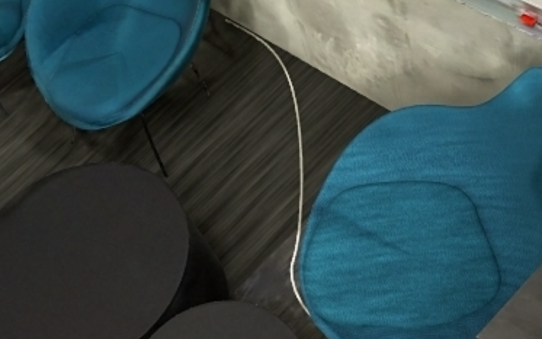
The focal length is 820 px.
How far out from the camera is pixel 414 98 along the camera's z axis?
9.274ft

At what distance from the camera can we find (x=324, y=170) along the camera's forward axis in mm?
2957

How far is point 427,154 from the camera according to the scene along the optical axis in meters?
2.352

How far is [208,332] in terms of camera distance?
2.231 m

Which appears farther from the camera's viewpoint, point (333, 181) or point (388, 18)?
point (388, 18)

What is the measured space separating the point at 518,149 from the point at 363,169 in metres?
0.452

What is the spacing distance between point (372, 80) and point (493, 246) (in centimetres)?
93.9

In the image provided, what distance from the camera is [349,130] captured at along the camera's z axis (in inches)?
119.42

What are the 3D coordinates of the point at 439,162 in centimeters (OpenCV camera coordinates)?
(47.1, -1.8, 234.5)

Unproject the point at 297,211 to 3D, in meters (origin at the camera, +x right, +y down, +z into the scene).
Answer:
(0.091, 0.149, 2.886)

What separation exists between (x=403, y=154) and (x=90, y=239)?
3.189 ft

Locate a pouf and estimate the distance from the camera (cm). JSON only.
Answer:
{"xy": [119, 259], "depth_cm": 243.2}

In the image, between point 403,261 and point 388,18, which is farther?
point 388,18

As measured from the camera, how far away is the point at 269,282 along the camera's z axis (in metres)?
2.749

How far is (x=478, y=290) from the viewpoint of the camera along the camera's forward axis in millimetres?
2135

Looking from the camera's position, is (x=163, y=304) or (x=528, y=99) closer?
(x=528, y=99)

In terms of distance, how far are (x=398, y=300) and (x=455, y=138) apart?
0.476 m

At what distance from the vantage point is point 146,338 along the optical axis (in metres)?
2.298
